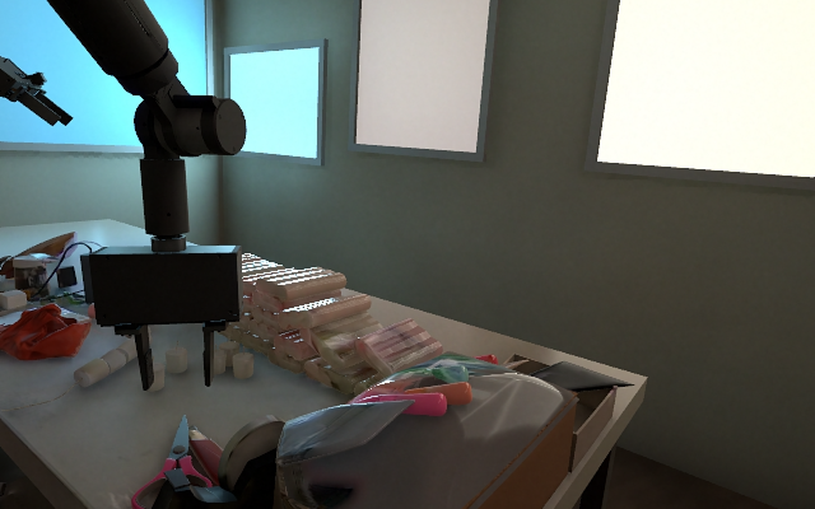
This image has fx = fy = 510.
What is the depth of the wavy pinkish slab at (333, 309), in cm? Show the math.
Actual span ≈ 18.6 cm
Opposite edges: (279, 323), (370, 300)
Span in pixels = √((370 - 279)² + (323 - 300)²) = 94 px
Depth = focal length × actual span / span in pixels = 510 × 18.6 / 94 = 100.9 cm
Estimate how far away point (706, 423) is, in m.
1.905
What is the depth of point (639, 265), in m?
1.971
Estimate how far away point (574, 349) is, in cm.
217.7
